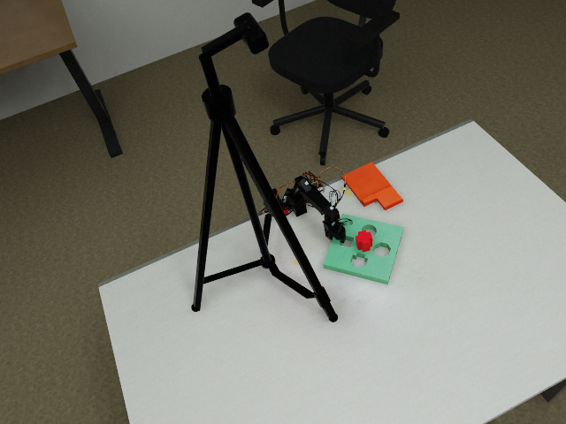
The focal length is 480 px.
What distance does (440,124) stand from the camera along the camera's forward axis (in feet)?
8.37

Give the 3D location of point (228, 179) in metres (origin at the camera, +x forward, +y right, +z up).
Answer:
(2.515, -0.285, 0.169)

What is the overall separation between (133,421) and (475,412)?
75.5cm

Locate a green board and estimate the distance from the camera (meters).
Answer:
(378, 268), 1.225 meters

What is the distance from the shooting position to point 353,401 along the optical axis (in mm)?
1059

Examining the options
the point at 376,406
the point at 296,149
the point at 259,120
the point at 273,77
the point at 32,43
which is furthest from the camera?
the point at 273,77

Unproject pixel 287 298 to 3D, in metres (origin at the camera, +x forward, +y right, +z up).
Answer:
(1.235, 0.013, -0.222)

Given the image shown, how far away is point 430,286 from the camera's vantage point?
120.1cm

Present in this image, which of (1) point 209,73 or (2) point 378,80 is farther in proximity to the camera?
(2) point 378,80

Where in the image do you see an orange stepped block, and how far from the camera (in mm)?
[363,186], 1409 mm

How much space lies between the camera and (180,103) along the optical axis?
2.96m

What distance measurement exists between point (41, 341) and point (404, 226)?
166.6 centimetres

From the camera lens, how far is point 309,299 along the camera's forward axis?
1224 millimetres

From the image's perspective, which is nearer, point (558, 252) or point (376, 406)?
point (376, 406)

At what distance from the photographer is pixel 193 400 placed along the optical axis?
43.64 inches

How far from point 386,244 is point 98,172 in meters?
1.94

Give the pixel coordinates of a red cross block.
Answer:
(366, 244)

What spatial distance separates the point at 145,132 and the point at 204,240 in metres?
1.98

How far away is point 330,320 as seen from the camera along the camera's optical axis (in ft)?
3.83

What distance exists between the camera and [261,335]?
118.3 cm
